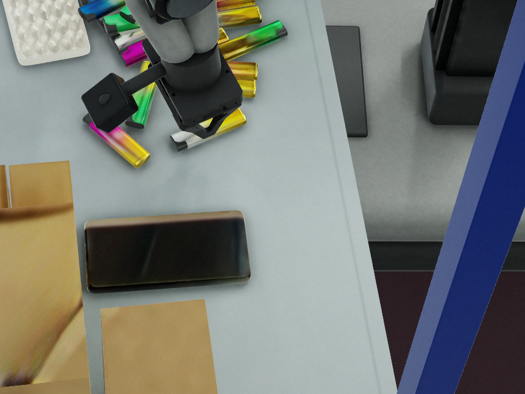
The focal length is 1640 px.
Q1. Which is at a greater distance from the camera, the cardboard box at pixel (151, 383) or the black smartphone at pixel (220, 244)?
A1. black smartphone

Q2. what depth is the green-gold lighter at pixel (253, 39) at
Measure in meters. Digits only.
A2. 1.76

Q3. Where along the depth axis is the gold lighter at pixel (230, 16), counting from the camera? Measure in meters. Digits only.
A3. 1.78

